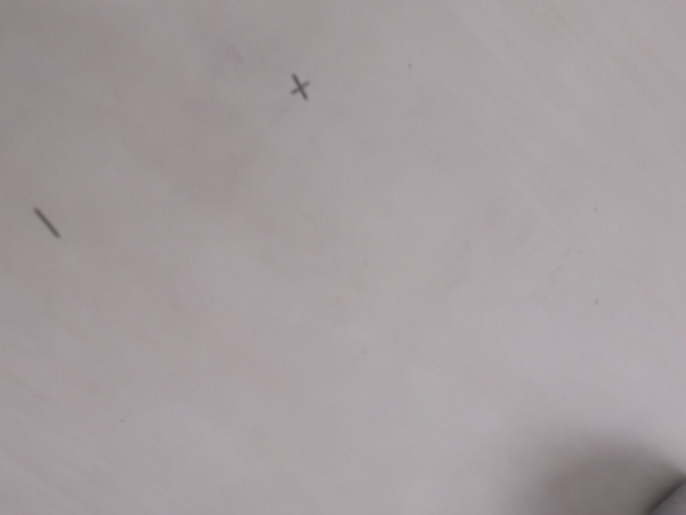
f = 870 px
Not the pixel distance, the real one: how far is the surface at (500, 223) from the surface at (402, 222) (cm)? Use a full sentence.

The distance from the surface at (500, 223) to the surface at (402, 222) is 4.2 cm.

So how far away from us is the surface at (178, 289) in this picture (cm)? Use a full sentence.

From the lens, the surface at (178, 289) is about 34.1 cm away.

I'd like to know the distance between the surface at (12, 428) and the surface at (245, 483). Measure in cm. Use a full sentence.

Going straight from the surface at (12, 428) to the surface at (245, 483) covers 9.8 cm.

